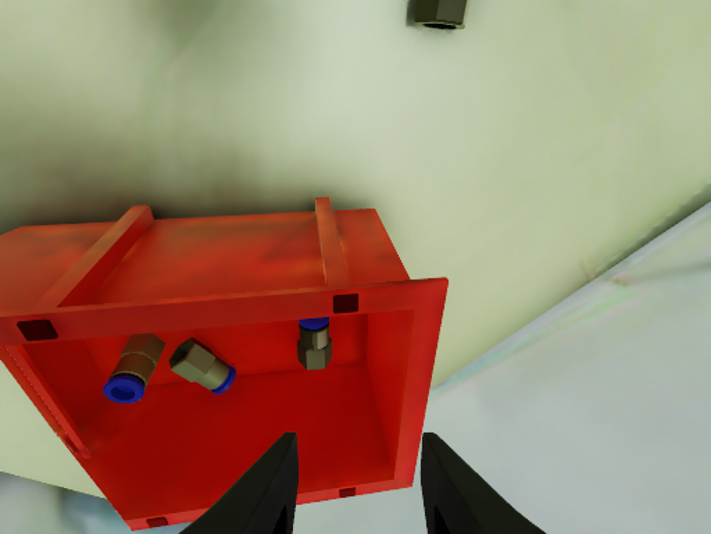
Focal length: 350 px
<question>If I'm looking through this camera, how far away is the pipe connector seen at (192,369)?</question>
<answer>166 mm</answer>
<question>Would you say the point at (171,340) lies more than 120 mm from where the camera is?</question>
<answer>Yes</answer>
<question>Guess how far the point at (347,519) is from the lens.</question>
<answer>225 mm</answer>
<question>Depth-wise, the point at (277,288) or the point at (10,365): which comes first?</question>
<answer>The point at (277,288)</answer>
<question>Give the depth of the point at (640,277) relative to the camera.</question>
<answer>178 mm</answer>
<question>How far away does the point at (174,263) sit from the point where this was shot?</question>
<answer>116 mm</answer>
